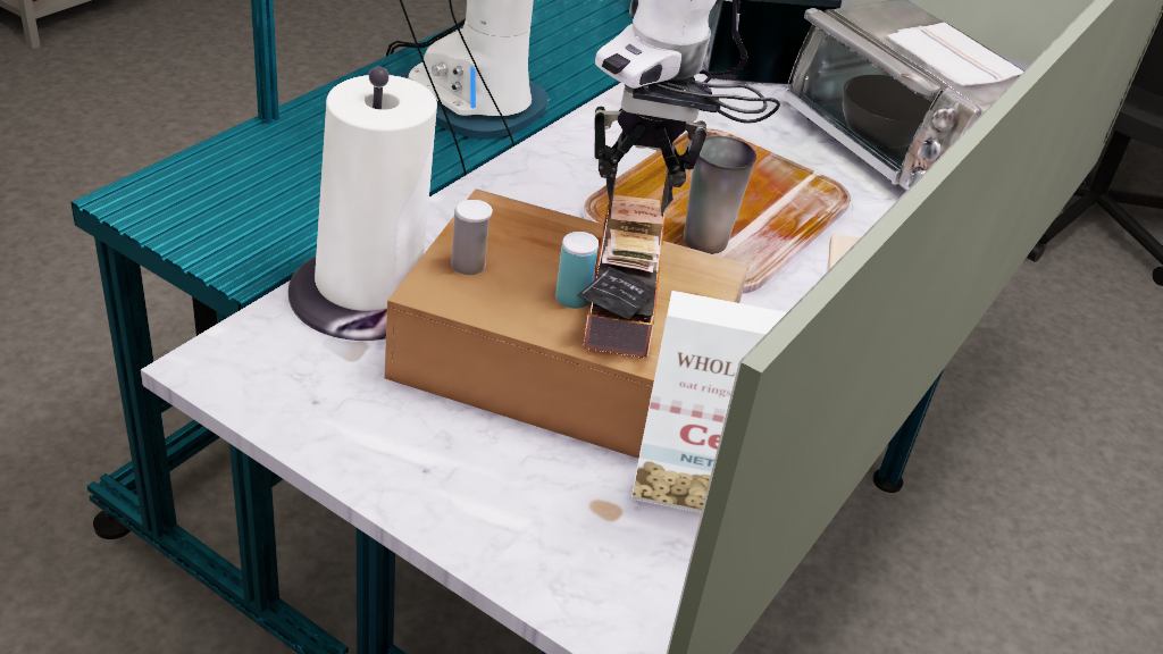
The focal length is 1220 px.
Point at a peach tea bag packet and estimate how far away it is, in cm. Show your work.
Pixel: (643, 212)
Edge pixels: (612, 207), (660, 212)
Size in pixels = sqrt((660 - 612)^2 + (212 - 207)^2) = 48 px
Real size: about 6.3 cm
Depth = focal length * real size / size in pixels = 1220 * 6.3 / 48 = 160.1 cm
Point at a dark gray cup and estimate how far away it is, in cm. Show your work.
Pixel: (718, 204)
Edge pixels: (690, 185), (741, 202)
Size in pixels = sqrt((741 - 690)^2 + (202 - 185)^2) = 54 px
Real size: about 7.8 cm
Depth = focal length * real size / size in pixels = 1220 * 7.8 / 54 = 176.2 cm
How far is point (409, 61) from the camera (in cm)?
228.2
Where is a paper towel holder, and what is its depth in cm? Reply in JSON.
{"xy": [328, 321], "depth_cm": 162.7}
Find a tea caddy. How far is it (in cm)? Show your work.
Pixel: (605, 338)
Edge pixels: (588, 314), (654, 323)
Size in pixels = sqrt((654 - 588)^2 + (323 - 314)^2) = 67 px
Real size: about 7.7 cm
Depth = focal length * real size / size in pixels = 1220 * 7.7 / 67 = 140.2 cm
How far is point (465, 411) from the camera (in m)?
1.543
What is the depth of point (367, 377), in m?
1.573
